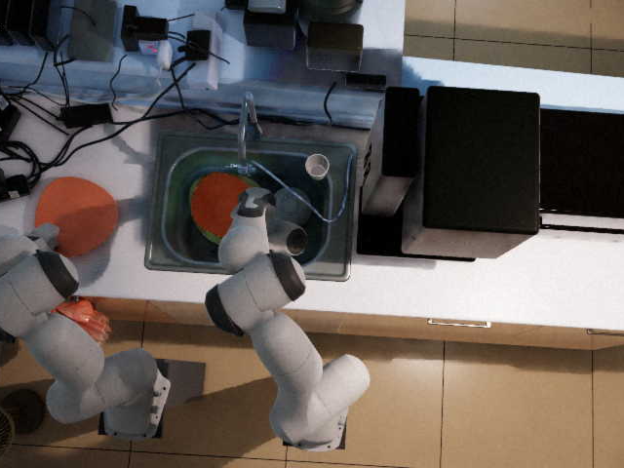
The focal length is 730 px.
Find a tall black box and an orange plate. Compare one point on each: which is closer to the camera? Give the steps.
Tall black box: pixel (440, 146), depth ≈ 154.4 cm
Orange plate: pixel (93, 215), depth ≈ 209.4 cm
Depths: 154.4 < 209.4
Answer: tall black box
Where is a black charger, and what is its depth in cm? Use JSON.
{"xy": [144, 25], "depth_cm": 185.0}
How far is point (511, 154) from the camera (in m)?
1.55
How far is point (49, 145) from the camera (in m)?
2.14
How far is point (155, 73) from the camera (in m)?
1.96
